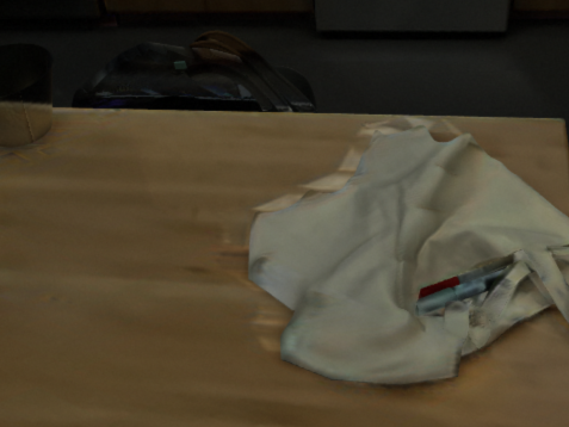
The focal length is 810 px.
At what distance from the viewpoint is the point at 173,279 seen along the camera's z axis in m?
0.979

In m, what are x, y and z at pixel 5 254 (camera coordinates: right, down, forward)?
(-0.365, 0.054, 1.042)

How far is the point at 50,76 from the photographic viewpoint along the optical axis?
1193mm

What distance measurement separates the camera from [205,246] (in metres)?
1.018

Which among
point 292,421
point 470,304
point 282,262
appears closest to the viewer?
point 292,421

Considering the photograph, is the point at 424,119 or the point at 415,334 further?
the point at 424,119

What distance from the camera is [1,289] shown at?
99.4 cm

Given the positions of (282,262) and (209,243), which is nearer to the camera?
(282,262)

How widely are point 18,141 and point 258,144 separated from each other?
0.370 m

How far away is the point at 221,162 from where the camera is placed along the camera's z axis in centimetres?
114.6

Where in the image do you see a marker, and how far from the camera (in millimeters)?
[476, 288], 891 millimeters

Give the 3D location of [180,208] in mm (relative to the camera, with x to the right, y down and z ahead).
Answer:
(-139, -7, 1079)

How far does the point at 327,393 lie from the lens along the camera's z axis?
83.4 cm

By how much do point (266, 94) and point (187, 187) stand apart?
26.2cm

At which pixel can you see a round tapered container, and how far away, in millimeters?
(1, 93), 1274 millimeters

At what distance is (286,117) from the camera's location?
1.215 meters

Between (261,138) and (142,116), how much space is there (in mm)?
208

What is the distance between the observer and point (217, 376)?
863 mm

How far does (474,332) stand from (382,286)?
0.106 m

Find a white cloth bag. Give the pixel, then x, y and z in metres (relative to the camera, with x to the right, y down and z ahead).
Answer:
(348, 325), at (0.068, 0.117, 0.854)
